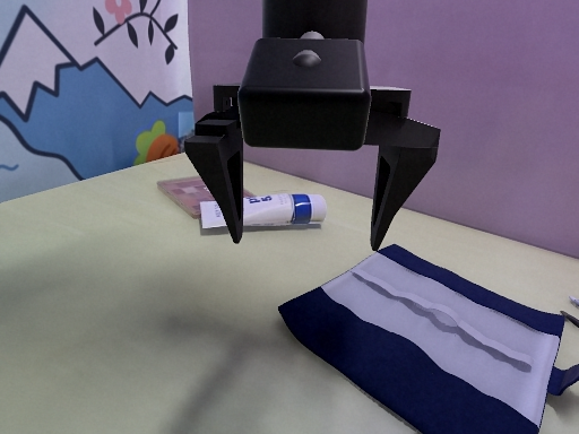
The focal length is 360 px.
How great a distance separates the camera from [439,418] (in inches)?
9.21

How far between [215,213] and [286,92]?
0.34m

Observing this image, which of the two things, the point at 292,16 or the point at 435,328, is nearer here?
the point at 292,16

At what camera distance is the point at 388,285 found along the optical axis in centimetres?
36.3

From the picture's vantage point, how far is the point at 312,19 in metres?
0.17

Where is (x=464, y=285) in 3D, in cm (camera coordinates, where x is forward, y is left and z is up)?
(39.4, -18.9, -7.4)

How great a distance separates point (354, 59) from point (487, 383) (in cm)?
27.0

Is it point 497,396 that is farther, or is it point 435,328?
point 435,328

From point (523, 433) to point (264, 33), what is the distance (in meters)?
0.29

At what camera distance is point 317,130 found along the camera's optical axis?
4.63 inches

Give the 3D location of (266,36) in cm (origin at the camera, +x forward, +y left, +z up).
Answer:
(19.2, 1.2, 9.5)

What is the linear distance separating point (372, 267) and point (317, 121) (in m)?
0.31

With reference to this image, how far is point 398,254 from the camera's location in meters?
0.43

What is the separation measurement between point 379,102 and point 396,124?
16 millimetres

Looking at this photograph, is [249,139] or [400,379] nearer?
[249,139]

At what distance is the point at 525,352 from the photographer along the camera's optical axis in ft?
1.03

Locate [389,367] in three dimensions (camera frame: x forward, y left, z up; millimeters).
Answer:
(256, -71, -107)

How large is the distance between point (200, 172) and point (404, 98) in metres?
0.12

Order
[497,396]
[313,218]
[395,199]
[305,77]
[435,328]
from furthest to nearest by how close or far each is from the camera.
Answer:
[313,218] → [435,328] → [497,396] → [395,199] → [305,77]

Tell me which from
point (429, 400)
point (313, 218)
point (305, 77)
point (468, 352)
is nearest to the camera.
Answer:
point (305, 77)

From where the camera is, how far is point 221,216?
1.423ft

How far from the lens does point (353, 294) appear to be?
35.3cm

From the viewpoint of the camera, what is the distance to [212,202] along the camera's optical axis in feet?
1.53
